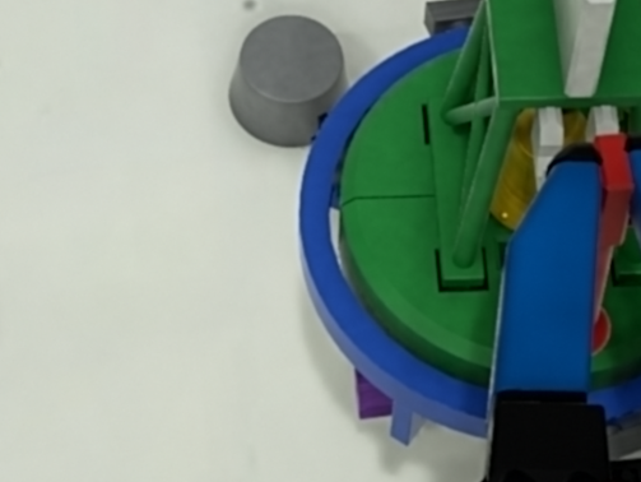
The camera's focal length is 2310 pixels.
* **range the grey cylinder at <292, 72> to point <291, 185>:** 1.3 inches
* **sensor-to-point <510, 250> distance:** 15.7 inches
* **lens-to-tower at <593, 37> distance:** 17.0 inches
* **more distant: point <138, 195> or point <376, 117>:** point <138, 195>
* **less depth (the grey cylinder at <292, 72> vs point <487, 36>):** point <487, 36>
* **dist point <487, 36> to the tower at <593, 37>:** 1.7 inches
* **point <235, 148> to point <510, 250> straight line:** 10.5 inches
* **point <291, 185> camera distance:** 25.8 inches
